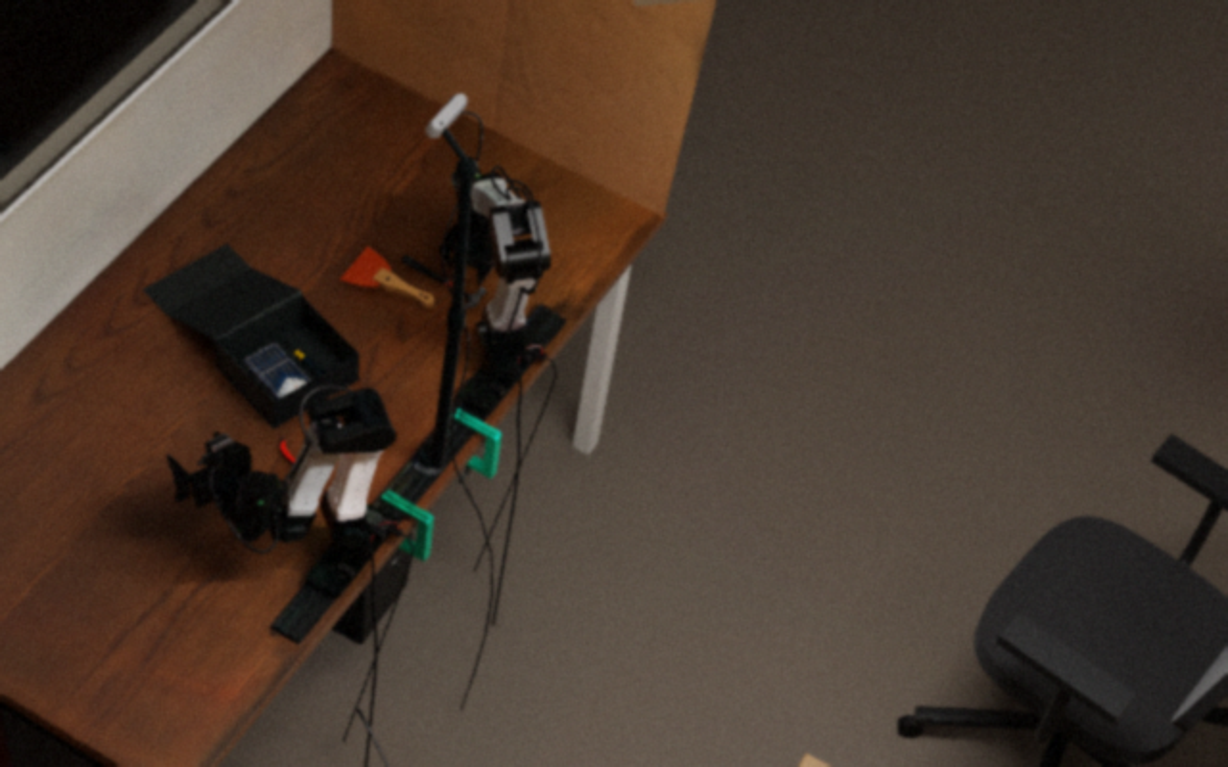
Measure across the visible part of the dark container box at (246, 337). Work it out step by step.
Real size ≈ 21.6 cm
Edge pixels: (215, 367), (299, 289)
Size in pixels = √((299 − 215)² + (367 − 289)²) = 115 px
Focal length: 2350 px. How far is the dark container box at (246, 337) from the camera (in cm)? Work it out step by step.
Distance = focal length × real size ÷ size in pixels = 2350 × 21.6 ÷ 115 = 441.4 cm
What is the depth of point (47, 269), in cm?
434.6
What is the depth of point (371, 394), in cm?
389.8
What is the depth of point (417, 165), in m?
4.814
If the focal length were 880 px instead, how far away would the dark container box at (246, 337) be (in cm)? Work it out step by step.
Distance = focal length × real size ÷ size in pixels = 880 × 21.6 ÷ 115 = 165.3 cm
